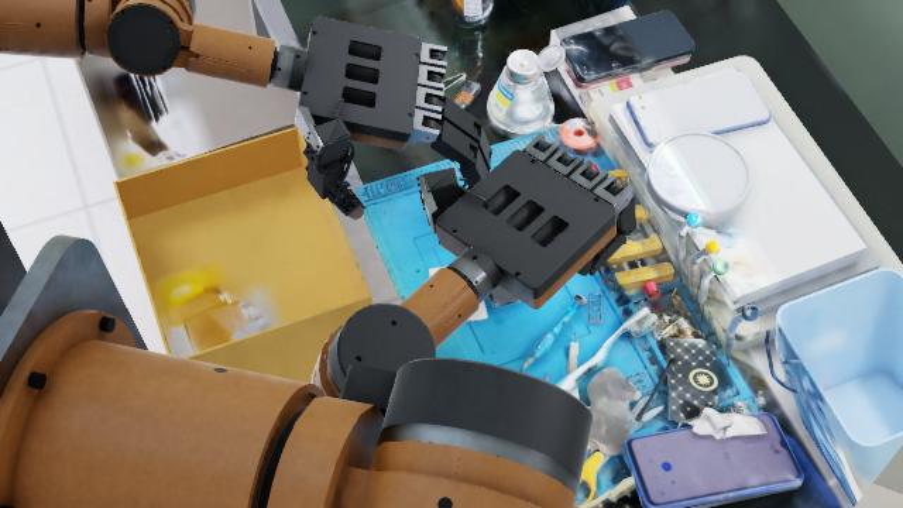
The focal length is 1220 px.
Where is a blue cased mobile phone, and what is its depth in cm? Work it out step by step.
Pixel: (669, 474)
Edge pixels: (633, 476), (789, 448)
Span in pixels = sqrt((789 - 633)^2 + (476 - 448)^2) = 158 px
Actual span: about 16.2 cm
Depth = focal length * actual span / span in pixels = 1220 * 16.2 / 158 = 125.1 cm
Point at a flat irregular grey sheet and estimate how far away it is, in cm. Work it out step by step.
Pixel: (608, 409)
Edge pixels: (612, 366), (612, 456)
Span in pixels = 456 - 366 = 90 px
Actual span: about 9.7 cm
Depth = focal length * actual span / span in pixels = 1220 * 9.7 / 90 = 131.5 cm
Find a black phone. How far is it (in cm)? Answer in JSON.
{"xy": [607, 59], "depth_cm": 146.1}
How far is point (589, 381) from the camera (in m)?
1.297
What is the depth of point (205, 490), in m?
0.676
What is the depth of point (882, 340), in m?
1.280
